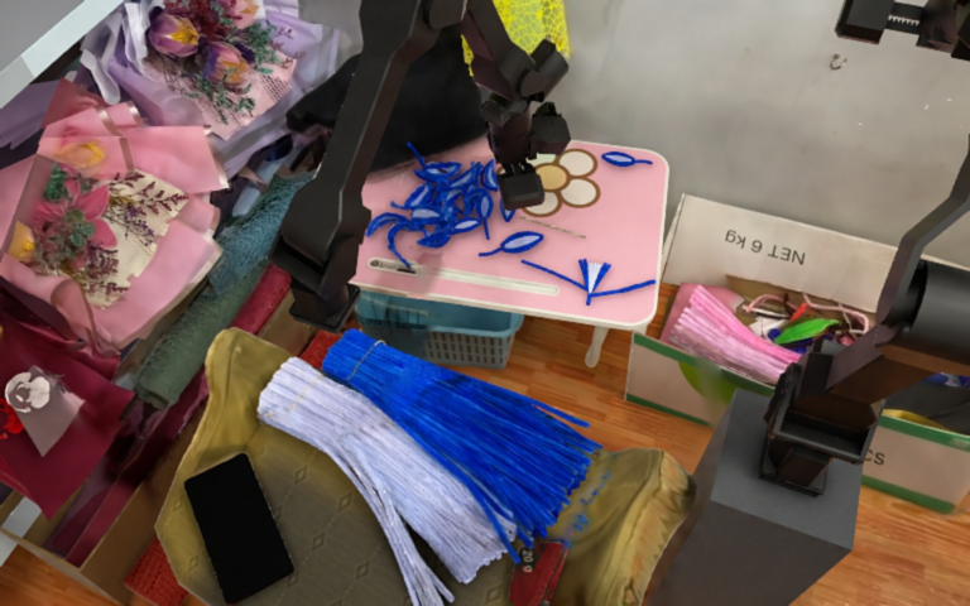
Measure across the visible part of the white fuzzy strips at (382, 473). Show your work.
Actual size ≈ 30.2 cm
Edge pixels: (289, 358), (469, 581)
Size in pixels = √((469 − 289)² + (581 − 358)²) = 287 px
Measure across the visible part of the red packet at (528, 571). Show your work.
Actual size ≈ 3.6 cm
Edge pixels: (514, 568), (549, 577)
Size in pixels = √((549 − 514)² + (577 − 568)²) = 36 px
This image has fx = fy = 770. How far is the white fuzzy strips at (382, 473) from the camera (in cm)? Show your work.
Distance from the camera = focal length × actual size / size in pixels = 770 × 30.2 / 287 = 81.0 cm
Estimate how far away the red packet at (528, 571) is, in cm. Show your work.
Distance from the camera = focal length × actual size / size in pixels = 770 × 3.6 / 36 = 77.0 cm
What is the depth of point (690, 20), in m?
1.138
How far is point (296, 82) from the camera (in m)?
1.305
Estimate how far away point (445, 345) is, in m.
1.353
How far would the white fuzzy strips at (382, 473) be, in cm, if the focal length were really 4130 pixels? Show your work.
Distance from the camera = focal length × actual size / size in pixels = 4130 × 30.2 / 287 = 434.6 cm
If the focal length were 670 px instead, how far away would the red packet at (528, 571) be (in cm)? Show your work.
Distance from the camera = focal length × actual size / size in pixels = 670 × 3.6 / 36 = 67.0 cm
